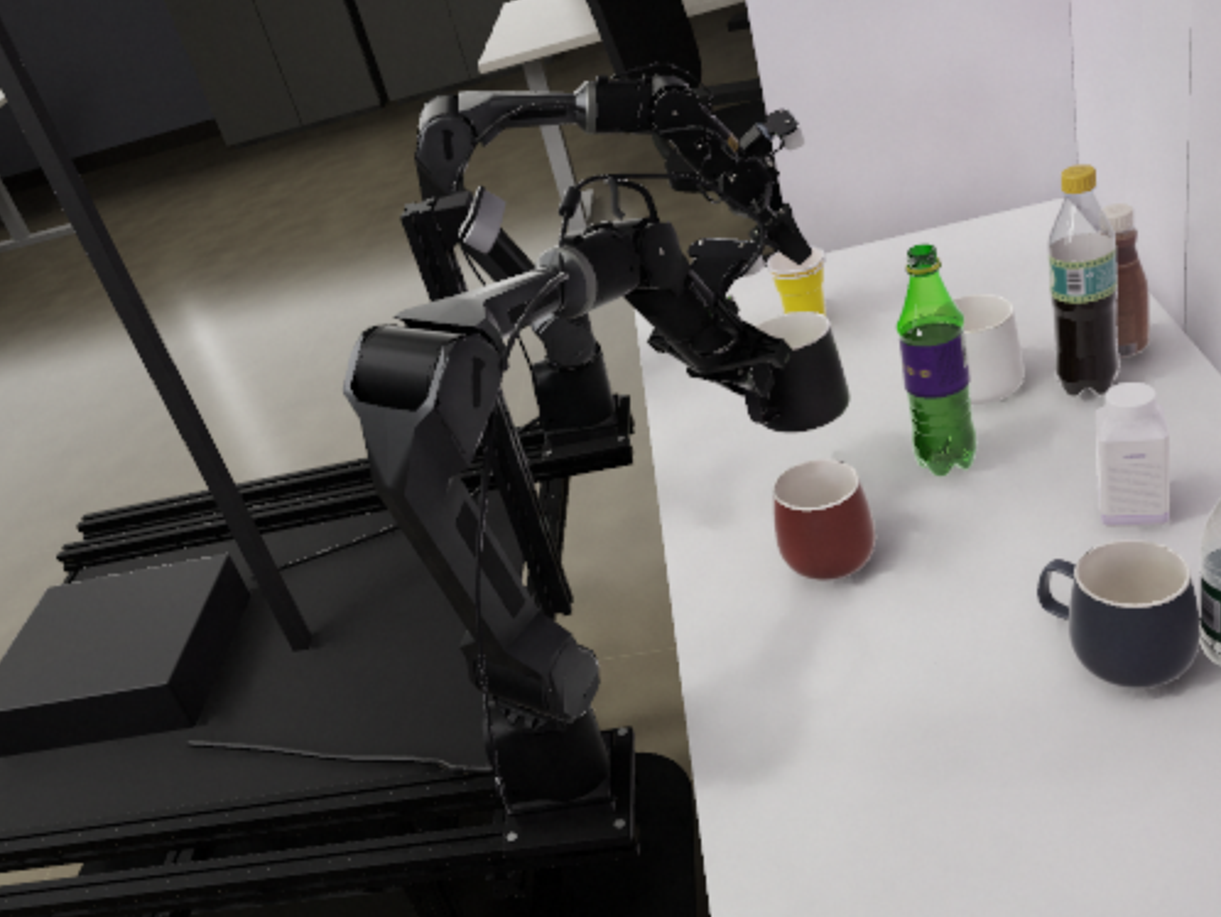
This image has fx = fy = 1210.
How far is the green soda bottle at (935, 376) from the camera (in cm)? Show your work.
Physical size ≈ 23.3 cm
Endpoints: (919, 245), (948, 473)
Size in the image = sqrt((948 - 919)^2 + (473 - 245)^2) = 230 px
Depth = focal length * physical size / size in the image = 1210 * 23.3 / 230 = 122.6 cm
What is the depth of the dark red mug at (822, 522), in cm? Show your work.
Physical size ≈ 11.6 cm
Endpoints: (807, 461), (836, 578)
Size in the image = sqrt((836 - 807)^2 + (578 - 461)^2) = 121 px
Depth = focal length * physical size / size in the image = 1210 * 11.6 / 121 = 116.0 cm
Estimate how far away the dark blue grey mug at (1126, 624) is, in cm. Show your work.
Physical size ≈ 11.4 cm
Endpoints: (1101, 544), (1146, 688)
Size in the image = sqrt((1146 - 1101)^2 + (688 - 544)^2) = 151 px
Depth = focal length * physical size / size in the image = 1210 * 11.4 / 151 = 91.4 cm
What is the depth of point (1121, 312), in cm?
126.4
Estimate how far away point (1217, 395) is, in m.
1.204
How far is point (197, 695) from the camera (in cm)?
135.1
